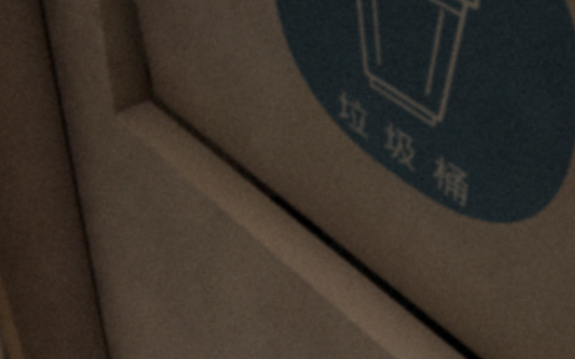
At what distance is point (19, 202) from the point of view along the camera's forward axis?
0.446 meters

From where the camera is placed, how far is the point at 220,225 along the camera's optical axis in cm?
35.5

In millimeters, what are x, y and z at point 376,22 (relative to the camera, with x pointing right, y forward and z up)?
(23, 250, 41)

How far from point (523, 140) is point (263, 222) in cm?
13.5

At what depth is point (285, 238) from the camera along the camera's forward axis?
0.336m

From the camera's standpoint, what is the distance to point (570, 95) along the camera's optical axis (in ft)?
0.680

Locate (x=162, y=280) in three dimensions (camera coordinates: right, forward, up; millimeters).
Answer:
(-57, 428, -46)

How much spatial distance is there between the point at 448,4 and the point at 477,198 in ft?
0.180

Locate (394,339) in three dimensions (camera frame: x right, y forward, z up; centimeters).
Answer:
(3.4, 30.0, -5.1)

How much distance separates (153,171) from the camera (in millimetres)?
384

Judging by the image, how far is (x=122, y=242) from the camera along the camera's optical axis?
0.448 metres

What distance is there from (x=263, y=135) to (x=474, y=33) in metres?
0.124

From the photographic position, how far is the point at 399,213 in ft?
0.941

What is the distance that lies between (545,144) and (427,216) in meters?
0.061

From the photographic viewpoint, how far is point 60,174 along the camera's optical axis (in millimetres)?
455

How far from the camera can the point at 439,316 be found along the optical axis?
29.8 centimetres

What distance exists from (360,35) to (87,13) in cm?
14.9
